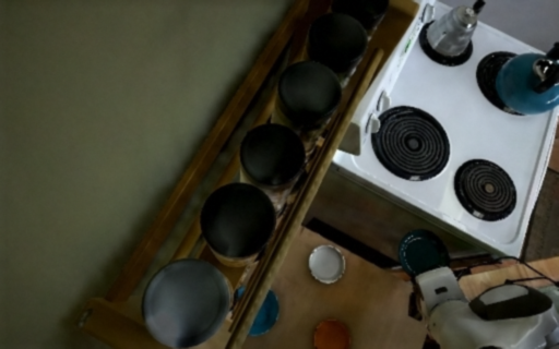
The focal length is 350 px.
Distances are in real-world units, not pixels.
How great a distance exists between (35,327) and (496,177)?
3.796 ft

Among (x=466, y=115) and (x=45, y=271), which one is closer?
(x=45, y=271)

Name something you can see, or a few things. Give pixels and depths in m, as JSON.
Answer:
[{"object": "spice jar", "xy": [174, 311], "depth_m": 0.171}, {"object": "silver gooseneck kettle", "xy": [451, 39], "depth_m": 1.111}]

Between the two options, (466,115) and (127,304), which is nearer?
(127,304)

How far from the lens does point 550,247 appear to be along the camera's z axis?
1941 millimetres

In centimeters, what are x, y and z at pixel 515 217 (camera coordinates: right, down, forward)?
(68.7, 12.5, 101.5)

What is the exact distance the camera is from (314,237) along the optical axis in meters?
0.932

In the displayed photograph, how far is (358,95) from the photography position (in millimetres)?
309

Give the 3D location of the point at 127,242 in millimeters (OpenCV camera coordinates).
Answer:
(-97, 43, 222)

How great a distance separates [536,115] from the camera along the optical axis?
113.9 cm

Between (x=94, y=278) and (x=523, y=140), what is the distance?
1269 mm

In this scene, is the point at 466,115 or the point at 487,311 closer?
the point at 487,311

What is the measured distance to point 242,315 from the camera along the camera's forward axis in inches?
9.59

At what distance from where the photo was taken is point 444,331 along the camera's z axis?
551 millimetres

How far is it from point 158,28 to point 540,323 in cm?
61.5

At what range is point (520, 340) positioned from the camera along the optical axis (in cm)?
48.6

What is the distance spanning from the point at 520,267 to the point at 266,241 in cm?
108.9

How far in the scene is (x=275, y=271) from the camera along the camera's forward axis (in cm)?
25.5
